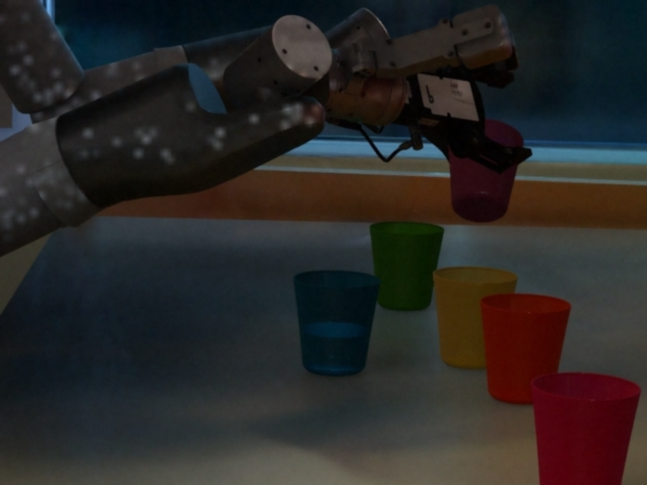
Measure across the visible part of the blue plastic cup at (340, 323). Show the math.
True size ≈ 6.5 cm
Opposite edges: (299, 323), (372, 323)
Apparent size = 372 - 299 = 73 px
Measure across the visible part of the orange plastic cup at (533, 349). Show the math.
True size ≈ 6.6 cm
Opposite edges: (485, 349), (561, 349)
Apparent size = 561 - 485 = 76 px
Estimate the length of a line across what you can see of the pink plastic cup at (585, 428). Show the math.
True size ≈ 6.9 cm
Opposite edges: (535, 428), (632, 428)
Apparent size = 632 - 535 = 97 px
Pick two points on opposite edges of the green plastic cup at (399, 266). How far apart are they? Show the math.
True size ≈ 6.6 cm
Opposite edges: (374, 266), (437, 266)
Apparent size = 437 - 374 = 63 px
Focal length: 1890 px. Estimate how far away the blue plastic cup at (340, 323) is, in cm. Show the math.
Distance = focal length × true size / apparent size = 1890 × 6.5 / 73 = 168.3 cm
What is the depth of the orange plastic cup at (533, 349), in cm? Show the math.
Distance = focal length × true size / apparent size = 1890 × 6.6 / 76 = 164.1 cm
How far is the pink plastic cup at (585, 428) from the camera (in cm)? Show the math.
Distance = focal length × true size / apparent size = 1890 × 6.9 / 97 = 134.4 cm
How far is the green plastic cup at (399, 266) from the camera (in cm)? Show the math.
Distance = focal length × true size / apparent size = 1890 × 6.6 / 63 = 198.0 cm
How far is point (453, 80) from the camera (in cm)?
167.2
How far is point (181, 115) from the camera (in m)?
1.522
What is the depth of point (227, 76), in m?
1.558
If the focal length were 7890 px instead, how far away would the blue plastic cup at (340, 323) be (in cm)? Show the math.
Distance = focal length × true size / apparent size = 7890 × 6.5 / 73 = 702.5 cm
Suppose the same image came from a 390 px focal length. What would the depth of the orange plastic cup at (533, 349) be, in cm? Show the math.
Distance = focal length × true size / apparent size = 390 × 6.6 / 76 = 33.9 cm
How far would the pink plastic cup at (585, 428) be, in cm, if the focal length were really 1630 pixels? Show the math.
Distance = focal length × true size / apparent size = 1630 × 6.9 / 97 = 115.9 cm
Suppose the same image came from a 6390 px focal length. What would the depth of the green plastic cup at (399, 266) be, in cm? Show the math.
Distance = focal length × true size / apparent size = 6390 × 6.6 / 63 = 669.4 cm
